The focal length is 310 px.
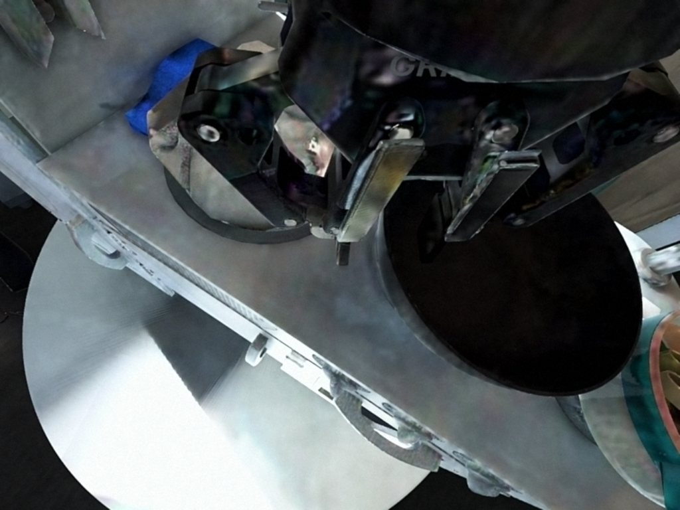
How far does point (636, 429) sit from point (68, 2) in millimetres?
414

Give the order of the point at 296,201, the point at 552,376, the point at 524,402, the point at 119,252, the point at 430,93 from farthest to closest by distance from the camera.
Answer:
the point at 119,252 > the point at 524,402 > the point at 552,376 > the point at 296,201 > the point at 430,93

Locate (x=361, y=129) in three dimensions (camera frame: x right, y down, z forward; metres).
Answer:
(0.006, -0.033, 0.082)

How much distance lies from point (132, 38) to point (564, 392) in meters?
0.374

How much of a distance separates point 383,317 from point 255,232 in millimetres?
122

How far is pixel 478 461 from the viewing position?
0.218 m

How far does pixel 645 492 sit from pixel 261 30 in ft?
1.678

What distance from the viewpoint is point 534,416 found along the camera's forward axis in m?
0.239

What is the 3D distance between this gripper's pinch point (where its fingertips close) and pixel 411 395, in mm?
120

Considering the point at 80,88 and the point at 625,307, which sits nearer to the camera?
the point at 625,307

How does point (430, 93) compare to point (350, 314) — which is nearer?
point (430, 93)

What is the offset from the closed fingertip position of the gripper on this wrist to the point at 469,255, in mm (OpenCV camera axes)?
(80, 3, 75)

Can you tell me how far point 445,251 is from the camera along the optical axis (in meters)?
0.246

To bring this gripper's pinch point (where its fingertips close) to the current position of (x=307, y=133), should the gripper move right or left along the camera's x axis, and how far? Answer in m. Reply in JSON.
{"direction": "left", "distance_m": 0.048}

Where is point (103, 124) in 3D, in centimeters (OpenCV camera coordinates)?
(-19.8, -10.9, 25.8)

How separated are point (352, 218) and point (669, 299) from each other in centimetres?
40.4

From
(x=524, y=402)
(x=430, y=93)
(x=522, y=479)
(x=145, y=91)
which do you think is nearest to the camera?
(x=430, y=93)

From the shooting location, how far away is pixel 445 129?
3.25 inches

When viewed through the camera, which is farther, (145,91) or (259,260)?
(145,91)

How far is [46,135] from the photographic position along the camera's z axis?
22.8 centimetres

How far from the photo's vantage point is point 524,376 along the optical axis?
18.5 centimetres

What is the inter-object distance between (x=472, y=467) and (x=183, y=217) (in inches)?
12.30

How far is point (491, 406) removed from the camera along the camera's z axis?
0.769ft

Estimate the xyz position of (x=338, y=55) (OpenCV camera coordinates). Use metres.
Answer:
(0.000, -0.042, 0.064)

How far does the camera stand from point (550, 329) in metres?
0.218

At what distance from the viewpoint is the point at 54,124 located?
0.750ft

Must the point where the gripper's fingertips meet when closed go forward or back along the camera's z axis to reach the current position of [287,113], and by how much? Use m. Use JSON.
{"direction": "forward", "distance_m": 0.054}
